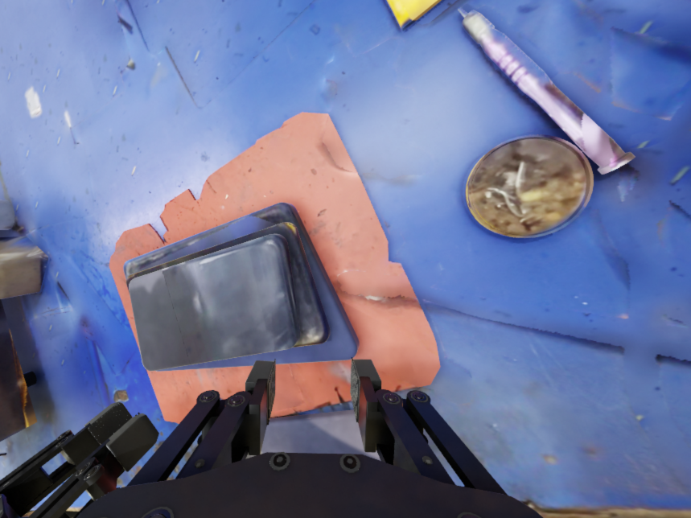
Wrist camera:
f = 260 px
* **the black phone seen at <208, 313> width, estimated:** 71 mm.
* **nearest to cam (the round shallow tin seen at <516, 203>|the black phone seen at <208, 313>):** The round shallow tin.
